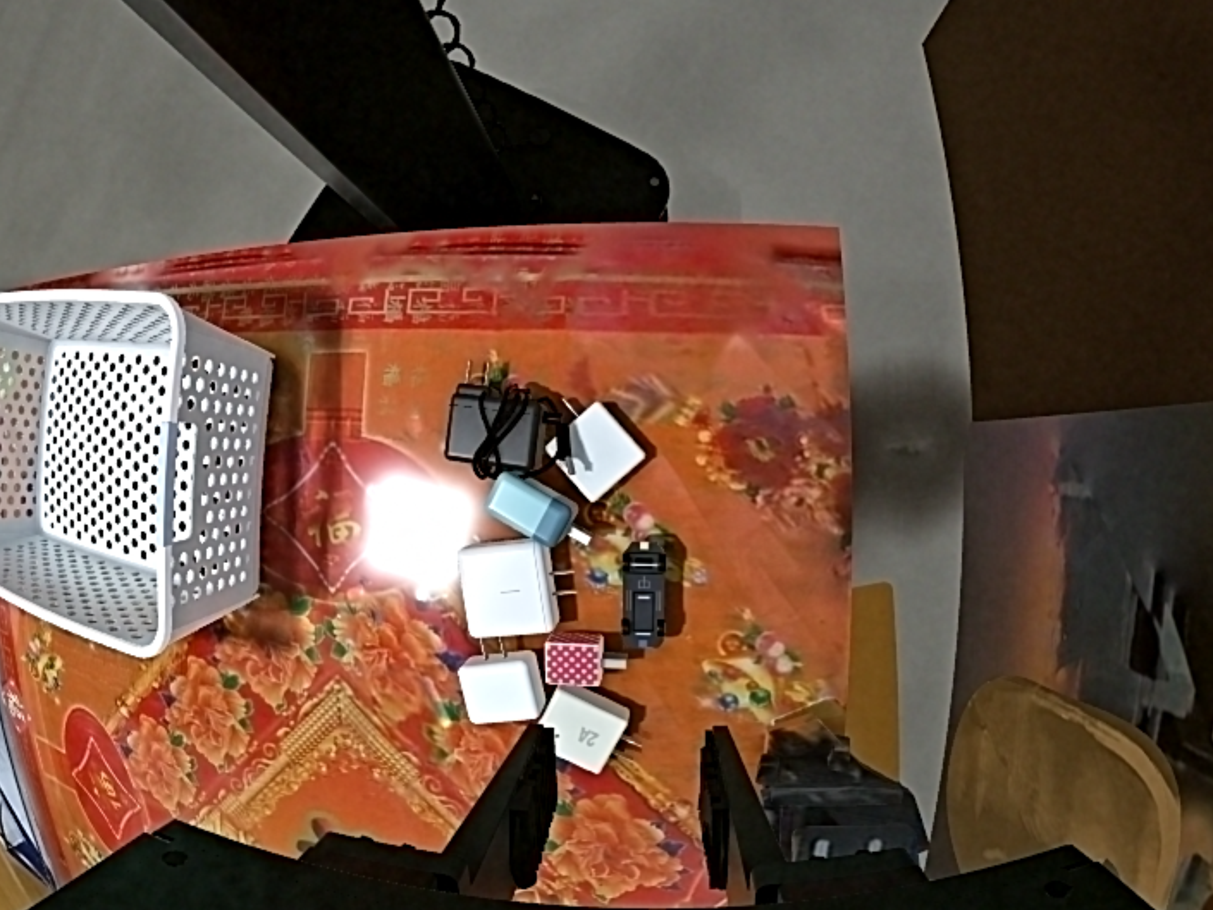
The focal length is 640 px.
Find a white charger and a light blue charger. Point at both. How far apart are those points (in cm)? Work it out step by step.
White charger: pixel (518, 699), depth ~ 35.3 cm
Light blue charger: pixel (508, 496), depth ~ 35.5 cm
Offset in the image plane ~ 12.7 cm
Depth offset = 35.5 - 35.3 = 0.2 cm
Total distance = sqrt(offset in the image plane**2 + depth offset**2) = sqrt(12.7**2 + 0.2**2) = 12.7 cm
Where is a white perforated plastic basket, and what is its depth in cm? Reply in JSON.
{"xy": [150, 329], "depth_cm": 34.6}
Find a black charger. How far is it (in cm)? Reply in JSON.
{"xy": [461, 442], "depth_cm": 36.8}
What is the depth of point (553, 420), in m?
0.380
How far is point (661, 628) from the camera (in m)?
0.361
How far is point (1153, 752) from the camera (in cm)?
29.5
